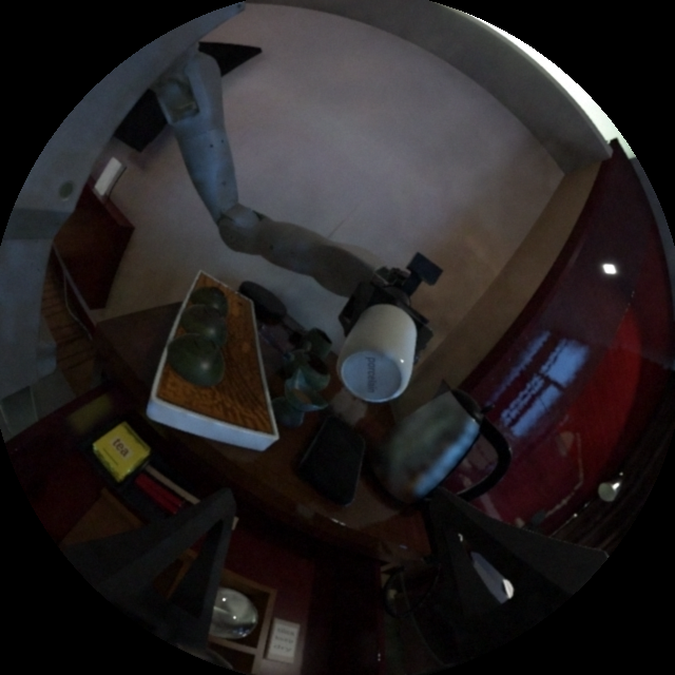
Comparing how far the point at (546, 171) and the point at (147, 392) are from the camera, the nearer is the point at (147, 392).
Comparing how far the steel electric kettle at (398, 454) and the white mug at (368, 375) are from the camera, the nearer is the white mug.
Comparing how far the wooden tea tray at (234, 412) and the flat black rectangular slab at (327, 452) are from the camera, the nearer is the wooden tea tray.
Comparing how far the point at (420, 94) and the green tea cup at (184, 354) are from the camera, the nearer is the green tea cup at (184, 354).
